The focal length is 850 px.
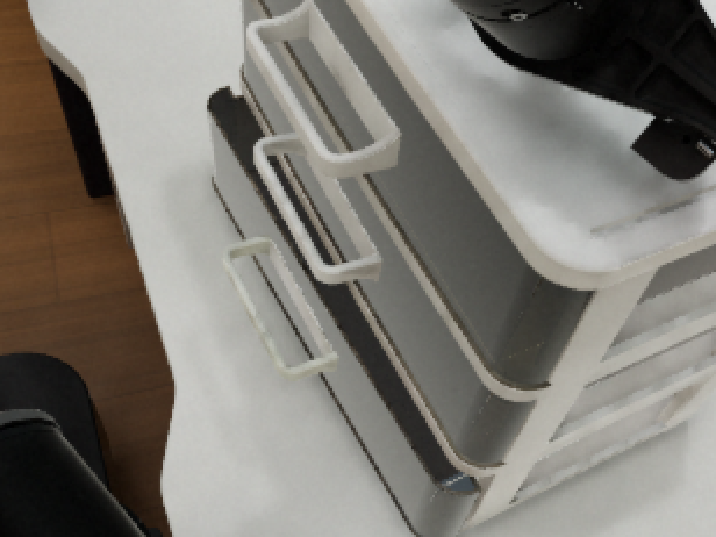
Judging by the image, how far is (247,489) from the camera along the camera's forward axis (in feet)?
1.743

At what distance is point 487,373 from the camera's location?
0.367 m

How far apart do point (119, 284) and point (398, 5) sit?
3.983 ft

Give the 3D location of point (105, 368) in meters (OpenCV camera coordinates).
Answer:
(-0.390, 0.159, 1.400)

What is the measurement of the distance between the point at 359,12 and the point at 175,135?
358 mm

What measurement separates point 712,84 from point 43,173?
5.002 feet

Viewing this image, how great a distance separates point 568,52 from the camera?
269mm

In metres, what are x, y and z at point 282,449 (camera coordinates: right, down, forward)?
(-0.047, 0.116, 0.547)

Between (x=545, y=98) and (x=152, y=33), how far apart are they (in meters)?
0.512

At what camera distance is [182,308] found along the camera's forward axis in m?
0.604

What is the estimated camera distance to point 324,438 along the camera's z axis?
0.553 meters

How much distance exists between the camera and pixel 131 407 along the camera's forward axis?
1.363 metres

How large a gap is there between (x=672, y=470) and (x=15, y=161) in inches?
54.89

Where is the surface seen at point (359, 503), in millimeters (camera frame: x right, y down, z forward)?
(2, 147, 529)

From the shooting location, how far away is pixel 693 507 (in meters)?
0.537

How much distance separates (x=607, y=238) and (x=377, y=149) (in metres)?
0.122

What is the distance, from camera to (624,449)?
1.823ft

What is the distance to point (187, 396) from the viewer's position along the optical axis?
0.566m
